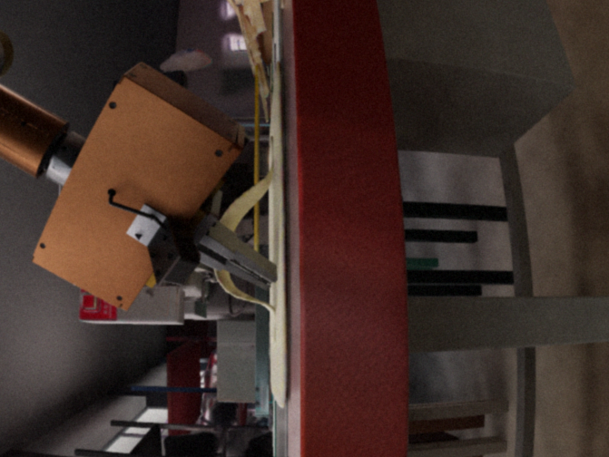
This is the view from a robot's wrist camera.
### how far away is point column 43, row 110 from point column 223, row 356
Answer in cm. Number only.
82.0

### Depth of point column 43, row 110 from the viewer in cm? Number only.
25.4

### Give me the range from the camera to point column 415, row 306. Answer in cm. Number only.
39.8

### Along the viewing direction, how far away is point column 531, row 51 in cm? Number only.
73.7

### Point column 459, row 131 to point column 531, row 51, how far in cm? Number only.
25.6

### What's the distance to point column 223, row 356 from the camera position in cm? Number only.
98.4

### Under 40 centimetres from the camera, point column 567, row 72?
Nope.

